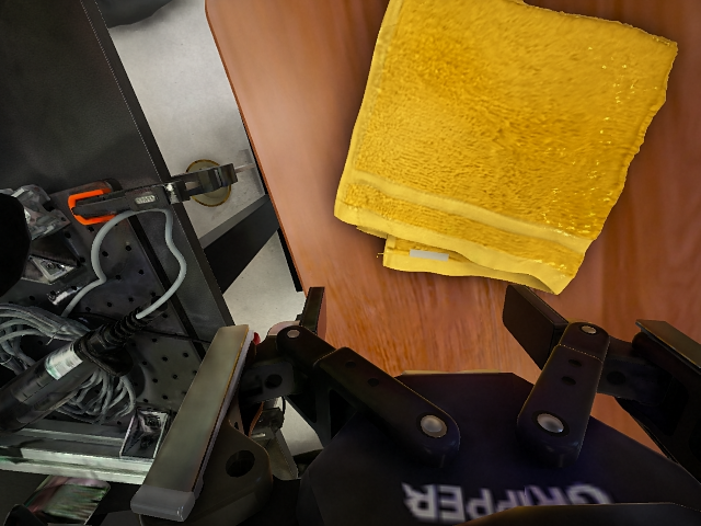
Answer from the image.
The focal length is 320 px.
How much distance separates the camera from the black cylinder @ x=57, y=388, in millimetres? 325 millimetres.
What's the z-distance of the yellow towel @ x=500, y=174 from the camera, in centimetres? 21.8 centimetres.
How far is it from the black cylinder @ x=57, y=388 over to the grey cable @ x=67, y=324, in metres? 0.068 metres.
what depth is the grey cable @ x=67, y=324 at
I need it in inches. 12.5 inches.
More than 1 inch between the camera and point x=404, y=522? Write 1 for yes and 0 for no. 1
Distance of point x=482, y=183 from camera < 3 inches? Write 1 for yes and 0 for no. 0
